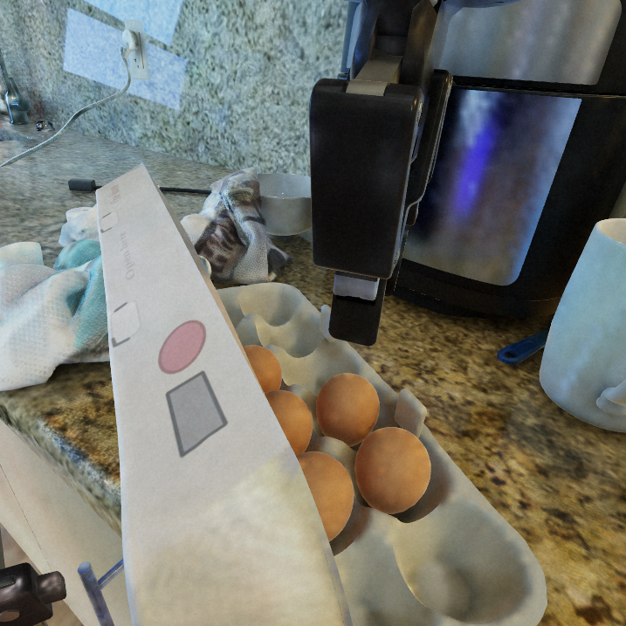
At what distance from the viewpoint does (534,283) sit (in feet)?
1.122

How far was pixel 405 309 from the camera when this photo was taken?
41.1 cm

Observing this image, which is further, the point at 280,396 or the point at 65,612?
the point at 65,612

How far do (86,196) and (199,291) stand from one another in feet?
2.152

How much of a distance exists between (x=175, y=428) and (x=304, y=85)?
0.762 metres

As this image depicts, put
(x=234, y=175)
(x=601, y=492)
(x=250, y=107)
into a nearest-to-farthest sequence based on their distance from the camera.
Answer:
(x=601, y=492) < (x=234, y=175) < (x=250, y=107)

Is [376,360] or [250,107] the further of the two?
[250,107]

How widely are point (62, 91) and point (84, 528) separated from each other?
1178 millimetres

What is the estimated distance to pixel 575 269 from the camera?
11.07 inches

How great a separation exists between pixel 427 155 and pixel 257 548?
0.128 metres

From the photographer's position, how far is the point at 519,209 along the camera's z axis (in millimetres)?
311

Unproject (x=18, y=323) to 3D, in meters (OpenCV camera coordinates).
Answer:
(-0.208, 0.008, 0.289)

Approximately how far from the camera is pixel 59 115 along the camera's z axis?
3.877 feet

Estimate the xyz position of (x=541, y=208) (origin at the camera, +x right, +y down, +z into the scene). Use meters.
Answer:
(0.167, -0.076, 0.308)

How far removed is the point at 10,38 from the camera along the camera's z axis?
3.851 ft

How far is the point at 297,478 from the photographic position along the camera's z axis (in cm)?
7.1

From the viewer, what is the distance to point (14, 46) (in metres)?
1.177
